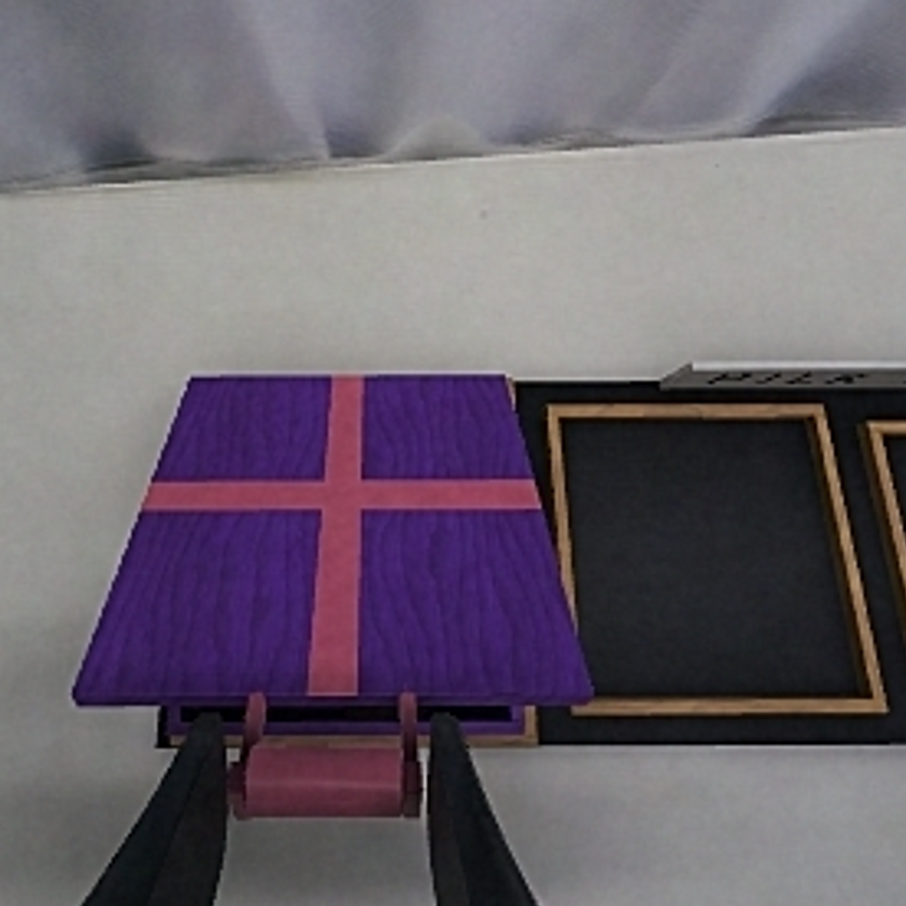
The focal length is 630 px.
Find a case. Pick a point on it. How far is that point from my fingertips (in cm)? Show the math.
Where the fingertips would meet: pixel (328, 756), depth ≈ 11.6 cm
Case: pixel (425, 599), depth ≈ 14.2 cm
Ahead = object depth - fingertip depth = 14.2 - 11.6 = 2.6 cm
Right of the fingertips ≈ 2.0 cm
Down from the fingertips ≈ -1.9 cm
Straight-line distance = √(ahead² + right² + down²) = √(2.6² + 2.0² + (-1.9)²) = 3.8 cm
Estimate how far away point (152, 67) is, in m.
0.223
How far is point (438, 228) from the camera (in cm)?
26.2
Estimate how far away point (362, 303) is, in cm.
25.2
